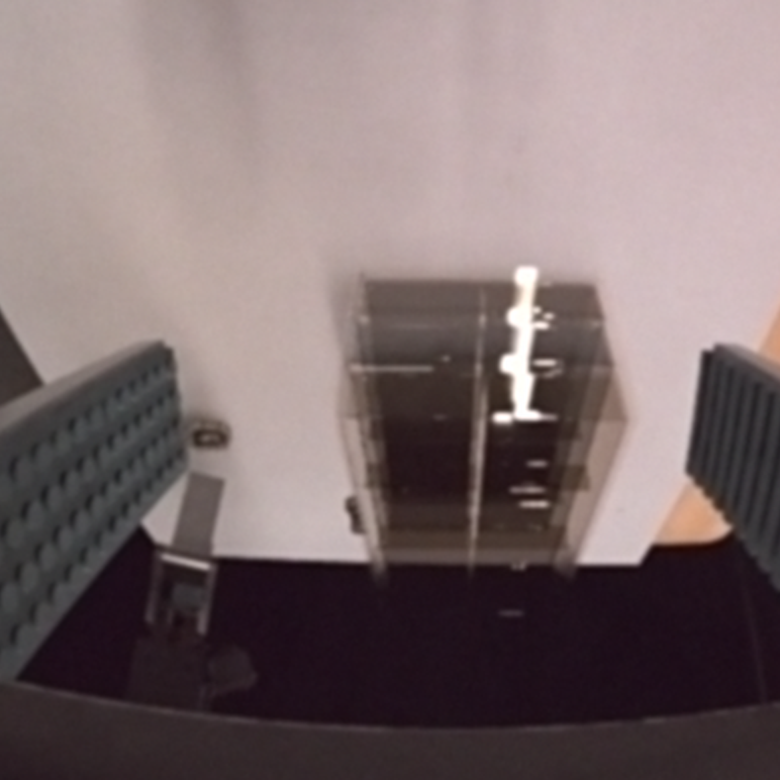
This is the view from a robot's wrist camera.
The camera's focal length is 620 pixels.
sideways offset of the surface at (330,253) from fingertips: 6 cm to the left
the clear plastic organizer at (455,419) distance along gripper axis: 14 cm
forward reach from the jaw tips to the surface at (330,253): 22 cm
